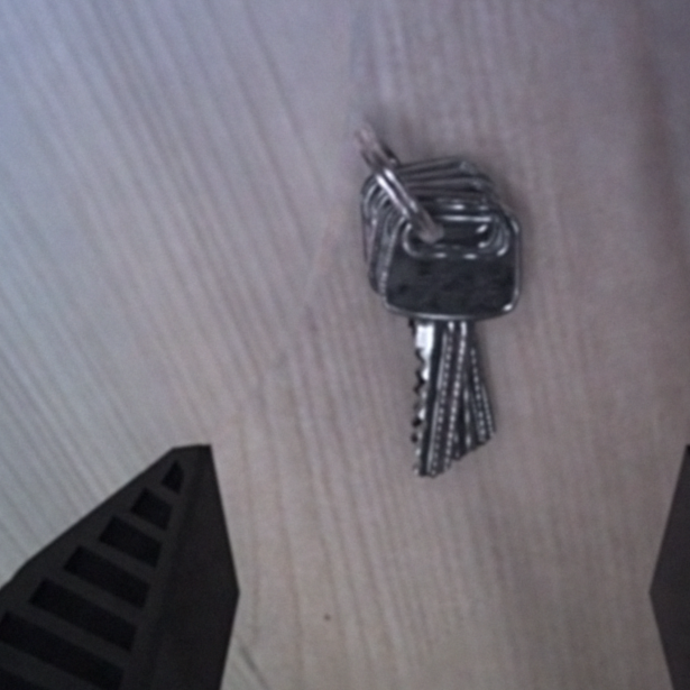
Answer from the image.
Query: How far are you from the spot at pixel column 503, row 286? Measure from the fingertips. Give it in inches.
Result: around 1.8 in
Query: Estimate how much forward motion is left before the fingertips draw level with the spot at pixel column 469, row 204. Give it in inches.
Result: around 1.8 in
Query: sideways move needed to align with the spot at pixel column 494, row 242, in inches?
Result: right: 0.3 in
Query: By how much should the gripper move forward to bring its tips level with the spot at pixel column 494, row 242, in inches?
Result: around 1.8 in
